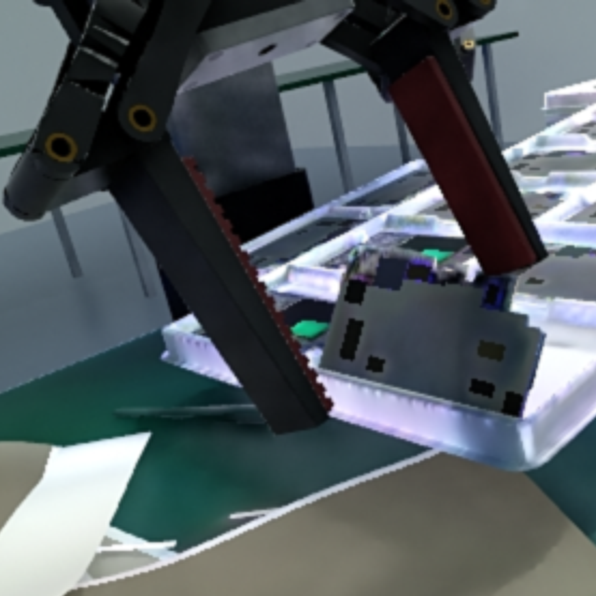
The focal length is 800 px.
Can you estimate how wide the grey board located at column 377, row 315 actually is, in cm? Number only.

4.4

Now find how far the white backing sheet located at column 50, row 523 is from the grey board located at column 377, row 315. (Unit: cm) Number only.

14.2

